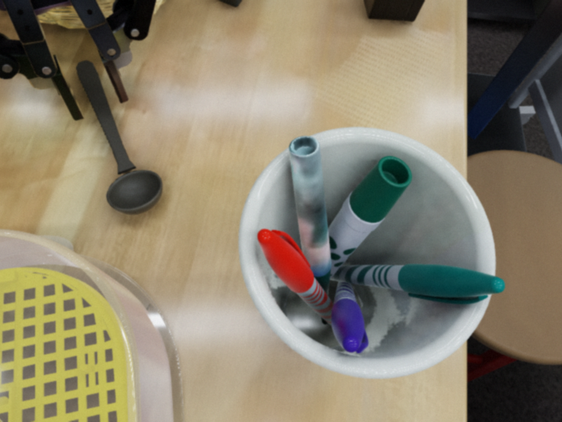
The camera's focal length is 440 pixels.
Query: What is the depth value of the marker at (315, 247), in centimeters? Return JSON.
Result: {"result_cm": 19.1}
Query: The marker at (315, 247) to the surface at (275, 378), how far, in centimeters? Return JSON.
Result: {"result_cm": 10.7}
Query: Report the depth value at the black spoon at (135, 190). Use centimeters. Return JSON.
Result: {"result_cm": 29.8}
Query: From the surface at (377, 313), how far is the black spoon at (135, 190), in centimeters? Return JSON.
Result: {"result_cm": 17.7}
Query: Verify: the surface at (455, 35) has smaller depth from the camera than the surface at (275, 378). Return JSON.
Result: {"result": false}
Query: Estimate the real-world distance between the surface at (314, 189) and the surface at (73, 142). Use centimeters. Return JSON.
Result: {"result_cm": 22.4}
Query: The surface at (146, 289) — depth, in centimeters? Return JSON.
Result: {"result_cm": 27.5}
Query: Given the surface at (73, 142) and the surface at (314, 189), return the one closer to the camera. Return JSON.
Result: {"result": "surface at (314, 189)"}
